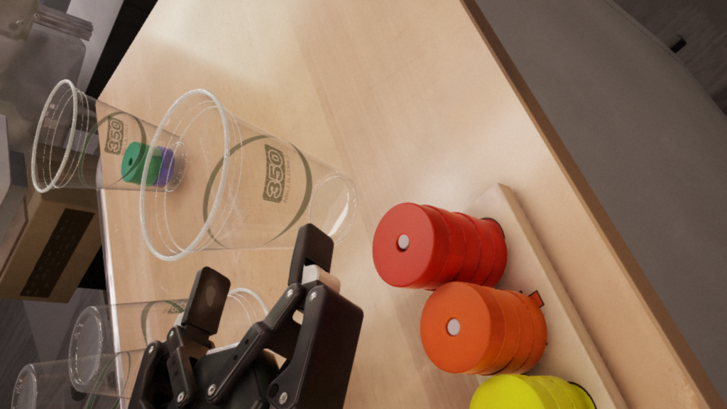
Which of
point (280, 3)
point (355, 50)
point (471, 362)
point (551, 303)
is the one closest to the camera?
point (471, 362)

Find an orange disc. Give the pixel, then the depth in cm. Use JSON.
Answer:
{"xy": [522, 354], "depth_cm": 26.8}

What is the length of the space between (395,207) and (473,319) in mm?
60

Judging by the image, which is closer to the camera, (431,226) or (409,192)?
(431,226)

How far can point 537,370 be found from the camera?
0.914 ft

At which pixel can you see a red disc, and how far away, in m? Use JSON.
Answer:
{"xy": [424, 243], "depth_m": 0.269}

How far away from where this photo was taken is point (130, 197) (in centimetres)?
65.5

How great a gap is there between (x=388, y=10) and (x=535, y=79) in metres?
0.107

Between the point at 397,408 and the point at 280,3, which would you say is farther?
the point at 280,3

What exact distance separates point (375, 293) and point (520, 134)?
124 millimetres

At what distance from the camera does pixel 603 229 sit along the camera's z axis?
0.926ft

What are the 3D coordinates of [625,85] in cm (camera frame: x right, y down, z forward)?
(22.4, -10.2, 55.3)

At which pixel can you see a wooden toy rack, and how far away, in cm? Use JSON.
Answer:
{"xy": [566, 353], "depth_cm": 27.0}

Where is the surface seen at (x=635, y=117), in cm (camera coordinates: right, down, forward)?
(20.7, -6.6, 49.1)

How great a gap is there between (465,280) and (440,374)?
70mm

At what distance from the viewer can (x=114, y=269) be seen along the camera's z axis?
25.68 inches

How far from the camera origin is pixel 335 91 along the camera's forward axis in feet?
1.437

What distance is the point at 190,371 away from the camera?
0.331 meters

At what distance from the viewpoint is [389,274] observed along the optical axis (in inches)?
11.06

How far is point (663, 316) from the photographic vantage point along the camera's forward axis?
265mm

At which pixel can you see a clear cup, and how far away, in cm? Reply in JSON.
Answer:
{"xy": [278, 185], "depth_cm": 34.5}
